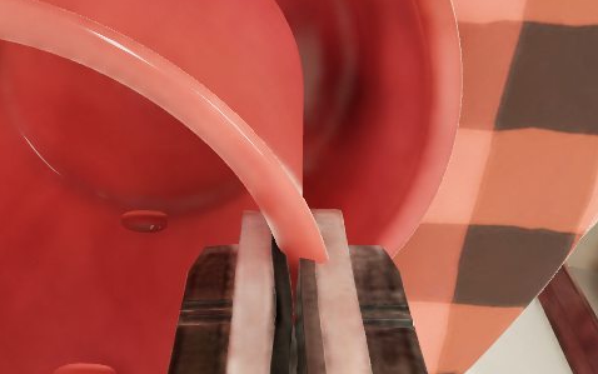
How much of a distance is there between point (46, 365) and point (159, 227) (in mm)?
47

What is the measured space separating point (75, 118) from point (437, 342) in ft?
0.614

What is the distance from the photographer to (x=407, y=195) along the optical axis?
0.548 ft

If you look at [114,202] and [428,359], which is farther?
[428,359]

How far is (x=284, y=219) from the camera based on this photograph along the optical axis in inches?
2.88

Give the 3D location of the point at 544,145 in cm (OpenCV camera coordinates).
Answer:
(8.8, -1.5, 21.8)

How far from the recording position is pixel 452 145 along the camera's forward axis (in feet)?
0.514

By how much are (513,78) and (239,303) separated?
16.4 cm

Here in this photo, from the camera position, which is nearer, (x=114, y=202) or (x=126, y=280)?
(x=126, y=280)

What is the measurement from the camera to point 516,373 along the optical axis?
0.898 m

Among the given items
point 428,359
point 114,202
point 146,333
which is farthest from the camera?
point 428,359

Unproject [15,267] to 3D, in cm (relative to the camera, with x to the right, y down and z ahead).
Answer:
(-6.5, 1.8, 13.6)

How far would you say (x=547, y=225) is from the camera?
23.6 centimetres

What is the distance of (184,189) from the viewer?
164 millimetres

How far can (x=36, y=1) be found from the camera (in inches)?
2.35

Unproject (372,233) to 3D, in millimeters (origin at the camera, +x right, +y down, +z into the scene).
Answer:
(21, 13, 178)

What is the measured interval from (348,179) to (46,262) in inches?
3.74

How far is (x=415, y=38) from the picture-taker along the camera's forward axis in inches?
6.02

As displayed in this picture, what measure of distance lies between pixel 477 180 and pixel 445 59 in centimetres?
9.2

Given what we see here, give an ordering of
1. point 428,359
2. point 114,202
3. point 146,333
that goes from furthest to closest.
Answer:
point 428,359 → point 114,202 → point 146,333

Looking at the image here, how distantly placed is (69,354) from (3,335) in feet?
0.046

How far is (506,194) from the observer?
229 millimetres
